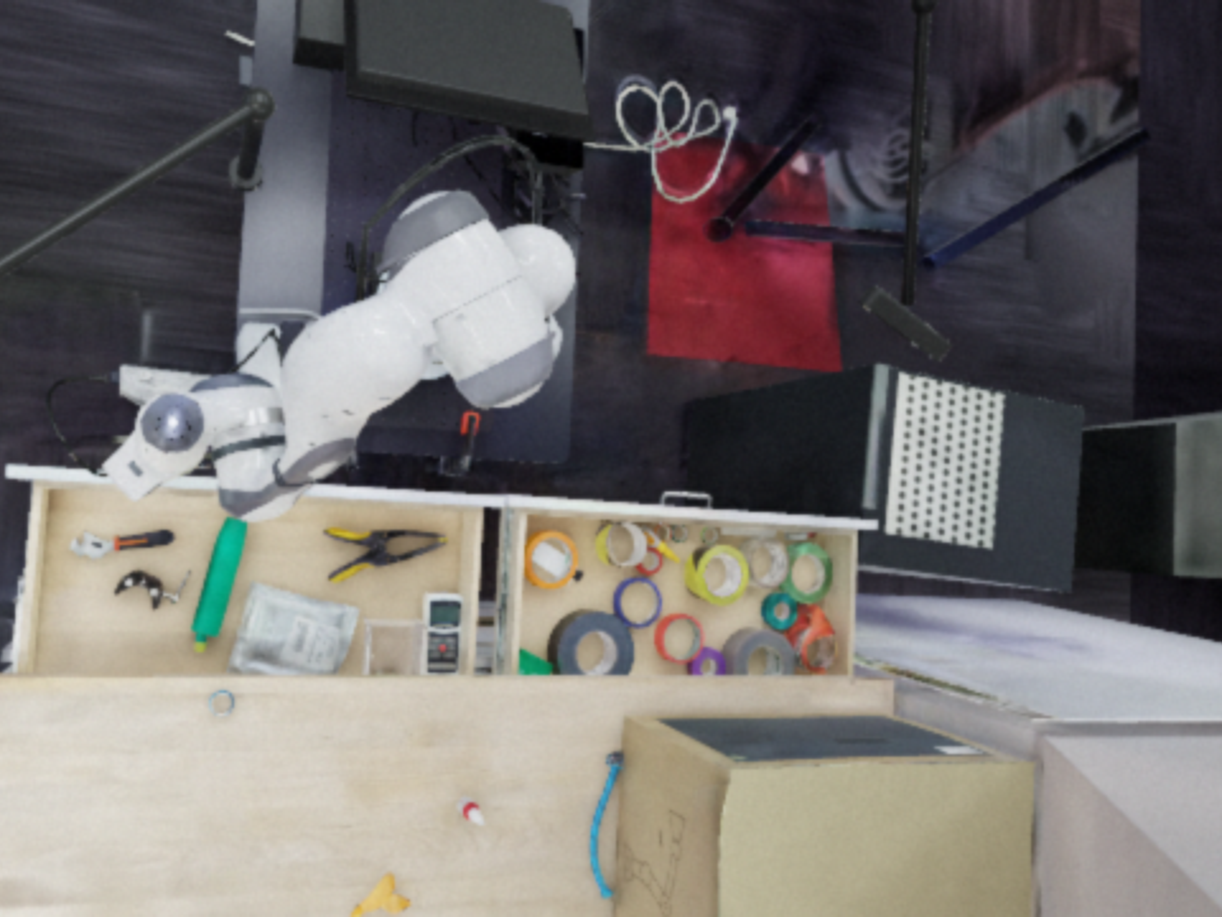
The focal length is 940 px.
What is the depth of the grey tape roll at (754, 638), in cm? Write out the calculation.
True size ≈ 14.3 cm
Edge pixels: (721, 650), (793, 650)
Apparent size = 793 - 721 = 72 px
Distance = focal length · true size / apparent size = 940 · 14.3 / 72 = 186.7 cm
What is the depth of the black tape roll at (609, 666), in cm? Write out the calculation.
True size ≈ 16.0 cm
Edge pixels: (547, 641), (633, 641)
Apparent size = 633 - 547 = 86 px
Distance = focal length · true size / apparent size = 940 · 16.0 / 86 = 174.9 cm
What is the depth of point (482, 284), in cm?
88.5
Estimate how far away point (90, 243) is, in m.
2.19
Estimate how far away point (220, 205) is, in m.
2.29
